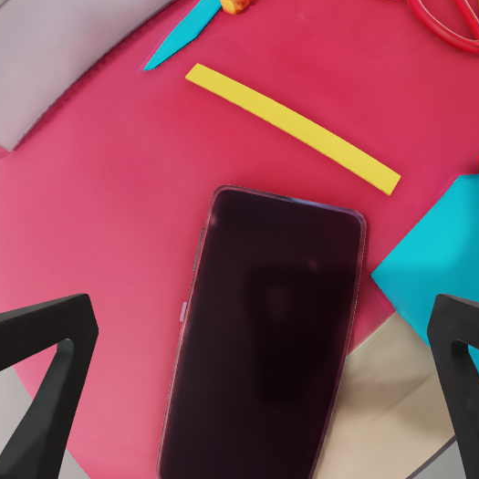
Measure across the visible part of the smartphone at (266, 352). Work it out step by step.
True span: about 8.0 cm
Edge pixels: (179, 335), (343, 368)
Span in the image = sqrt((343 - 179)^2 + (368 - 335)^2) = 167 px
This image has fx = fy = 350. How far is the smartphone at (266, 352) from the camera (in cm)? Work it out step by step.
Depth = focal length * true span / span in the image = 350 * 8.0 / 167 = 16.8 cm
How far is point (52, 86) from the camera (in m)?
0.194
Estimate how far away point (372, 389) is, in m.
0.158
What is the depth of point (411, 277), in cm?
16.3
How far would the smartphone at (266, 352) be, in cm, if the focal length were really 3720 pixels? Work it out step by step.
Depth = focal length * true span / span in the image = 3720 * 8.0 / 167 = 178.2 cm
